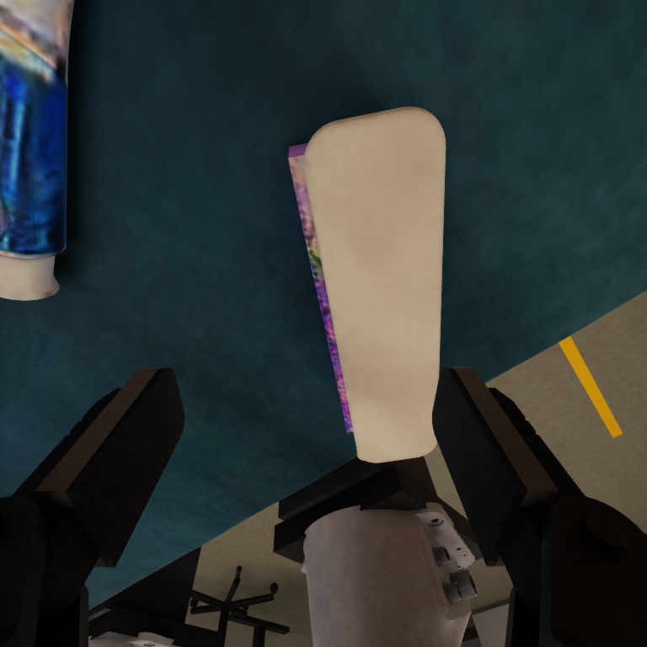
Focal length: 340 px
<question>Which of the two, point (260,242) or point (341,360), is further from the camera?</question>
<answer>point (260,242)</answer>
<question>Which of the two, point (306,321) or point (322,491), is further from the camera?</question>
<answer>point (322,491)</answer>
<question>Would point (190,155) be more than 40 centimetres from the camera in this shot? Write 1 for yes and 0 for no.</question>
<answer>0</answer>
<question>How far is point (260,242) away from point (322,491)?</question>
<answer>roughly 29 centimetres</answer>
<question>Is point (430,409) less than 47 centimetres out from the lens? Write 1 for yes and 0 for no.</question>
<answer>1</answer>
